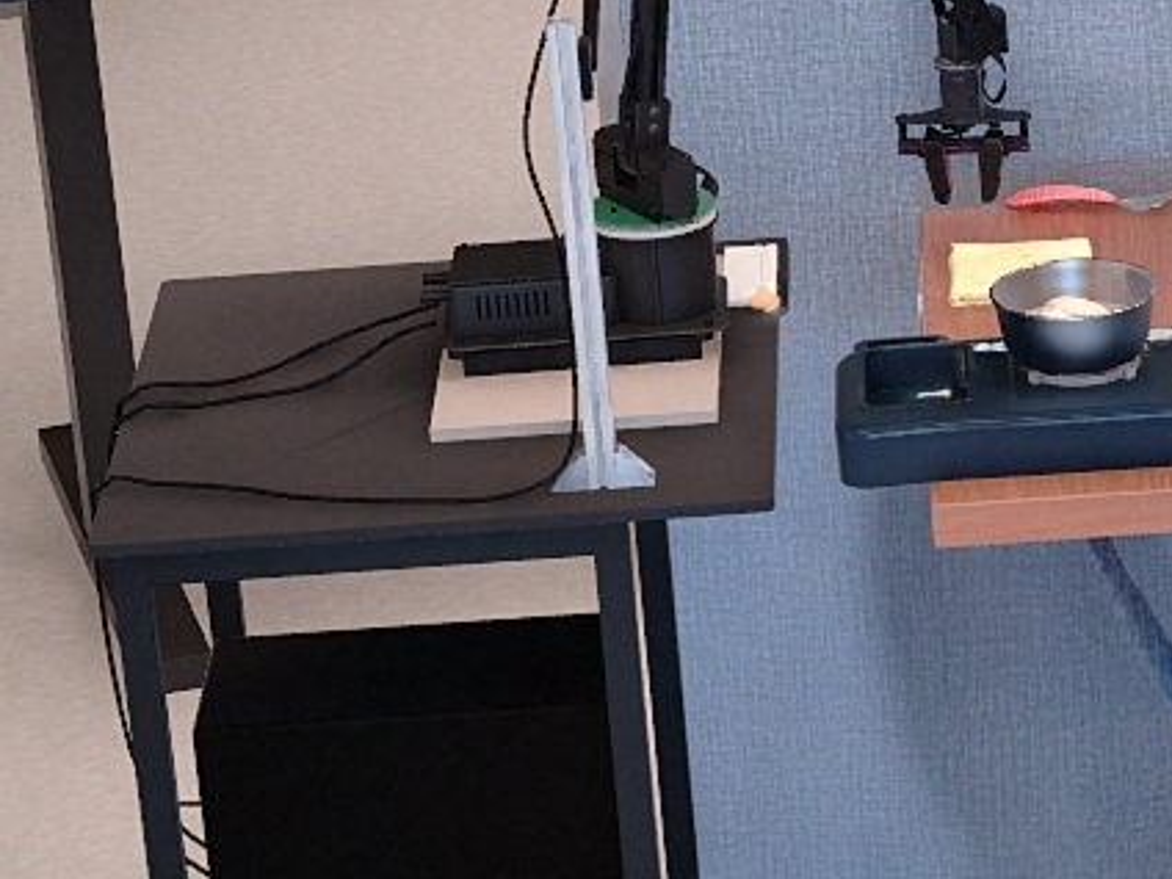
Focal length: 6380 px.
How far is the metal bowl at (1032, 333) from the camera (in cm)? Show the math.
True size ≈ 10.7 cm
Edge pixels: (998, 316), (1152, 316)
Size in the image = 1152 - 998 = 154 px
Distance = focal length · true size / size in the image = 6380 · 10.7 / 154 = 443.3 cm
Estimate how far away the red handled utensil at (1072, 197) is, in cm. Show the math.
True size ≈ 12.2 cm
Edge pixels: (1011, 197), (1171, 197)
Size in the image = 1171 - 1011 = 160 px
Distance = focal length · true size / size in the image = 6380 · 12.2 / 160 = 486.5 cm
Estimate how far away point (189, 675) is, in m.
5.93
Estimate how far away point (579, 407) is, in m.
4.55
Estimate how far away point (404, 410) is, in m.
4.60
